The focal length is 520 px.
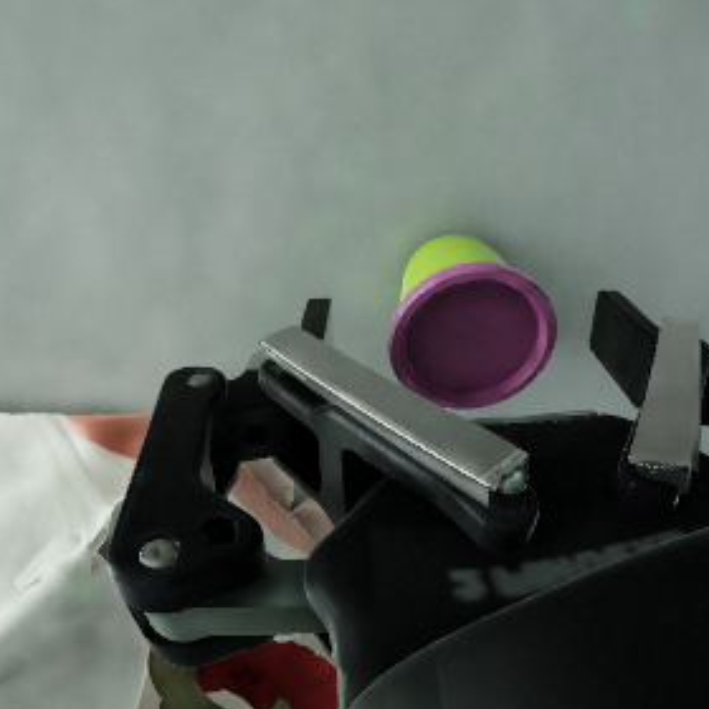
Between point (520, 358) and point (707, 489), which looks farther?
point (520, 358)

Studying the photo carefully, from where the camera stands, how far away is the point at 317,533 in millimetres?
262

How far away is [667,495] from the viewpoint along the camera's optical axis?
0.228 feet

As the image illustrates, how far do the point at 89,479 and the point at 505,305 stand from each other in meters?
0.187

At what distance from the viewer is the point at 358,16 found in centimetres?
14.8

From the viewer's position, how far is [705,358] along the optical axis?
10.8 cm

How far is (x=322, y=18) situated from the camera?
0.148 meters

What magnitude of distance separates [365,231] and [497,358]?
0.068 meters

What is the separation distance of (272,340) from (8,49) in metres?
0.169

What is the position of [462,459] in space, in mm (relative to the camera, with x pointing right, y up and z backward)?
(15, -16, -75)

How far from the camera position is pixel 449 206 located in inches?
7.15

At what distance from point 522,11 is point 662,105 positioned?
6.8 centimetres

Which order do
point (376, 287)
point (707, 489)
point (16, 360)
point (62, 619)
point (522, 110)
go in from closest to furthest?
point (707, 489)
point (62, 619)
point (522, 110)
point (376, 287)
point (16, 360)

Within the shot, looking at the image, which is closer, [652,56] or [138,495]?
[138,495]

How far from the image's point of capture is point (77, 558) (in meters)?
0.150

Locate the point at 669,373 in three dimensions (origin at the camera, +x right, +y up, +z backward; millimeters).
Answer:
(61, -6, -90)

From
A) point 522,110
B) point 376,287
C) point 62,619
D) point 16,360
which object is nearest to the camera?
point 62,619

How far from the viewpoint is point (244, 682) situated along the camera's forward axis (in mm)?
231

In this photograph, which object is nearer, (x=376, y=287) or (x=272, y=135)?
(x=272, y=135)

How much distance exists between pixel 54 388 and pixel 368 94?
0.197 m

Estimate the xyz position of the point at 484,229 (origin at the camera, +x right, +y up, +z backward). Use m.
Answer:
(0.049, 0.046, -0.186)

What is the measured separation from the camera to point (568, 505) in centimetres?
7.9

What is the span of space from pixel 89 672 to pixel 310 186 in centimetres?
18.7
